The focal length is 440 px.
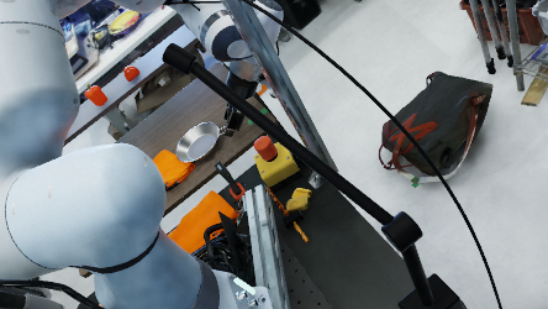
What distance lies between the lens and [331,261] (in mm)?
749

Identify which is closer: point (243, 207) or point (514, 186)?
point (243, 207)

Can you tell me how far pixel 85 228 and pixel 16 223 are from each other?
2.89 inches

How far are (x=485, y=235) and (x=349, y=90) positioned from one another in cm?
98.9

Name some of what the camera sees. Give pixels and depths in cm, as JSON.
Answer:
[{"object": "yellow emergency stop box", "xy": [273, 169], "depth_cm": 87.2}, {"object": "silver pan", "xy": [190, 151], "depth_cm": 121.4}]

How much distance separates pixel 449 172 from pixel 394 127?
10.39 inches

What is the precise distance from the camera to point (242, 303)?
622 mm

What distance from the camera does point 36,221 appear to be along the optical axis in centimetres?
40.7

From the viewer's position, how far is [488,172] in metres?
1.549

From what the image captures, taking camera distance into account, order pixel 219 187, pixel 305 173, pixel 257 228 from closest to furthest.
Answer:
pixel 257 228, pixel 305 173, pixel 219 187

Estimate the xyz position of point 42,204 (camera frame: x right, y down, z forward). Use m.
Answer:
(-0.210, 0.046, 0.404)

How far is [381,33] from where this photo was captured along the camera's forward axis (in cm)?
232.3

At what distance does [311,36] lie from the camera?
262.6cm

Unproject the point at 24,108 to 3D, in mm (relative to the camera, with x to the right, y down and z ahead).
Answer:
(-246, -45, 439)

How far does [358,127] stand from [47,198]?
168.9 centimetres

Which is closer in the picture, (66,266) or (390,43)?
(66,266)

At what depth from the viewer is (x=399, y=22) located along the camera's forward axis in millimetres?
2313

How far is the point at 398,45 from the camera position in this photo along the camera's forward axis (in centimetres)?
220.7
